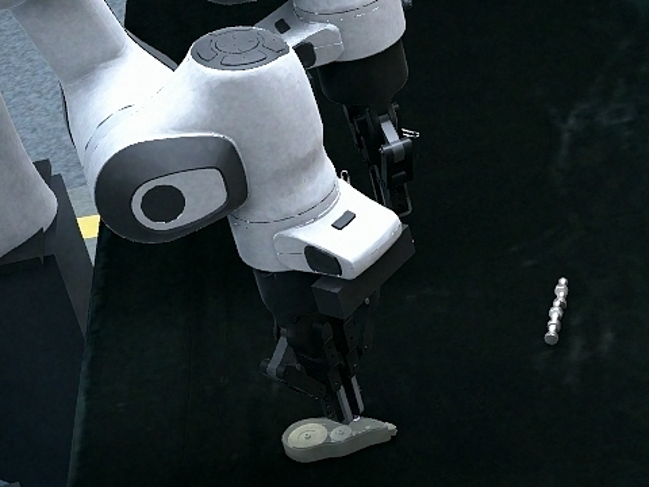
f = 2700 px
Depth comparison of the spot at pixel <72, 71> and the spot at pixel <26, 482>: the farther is the spot at pixel <26, 482>.
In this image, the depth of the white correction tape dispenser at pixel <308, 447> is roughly 2.15 m.
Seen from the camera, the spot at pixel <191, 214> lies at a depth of 1.97 m.
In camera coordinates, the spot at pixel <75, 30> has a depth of 2.01 m.
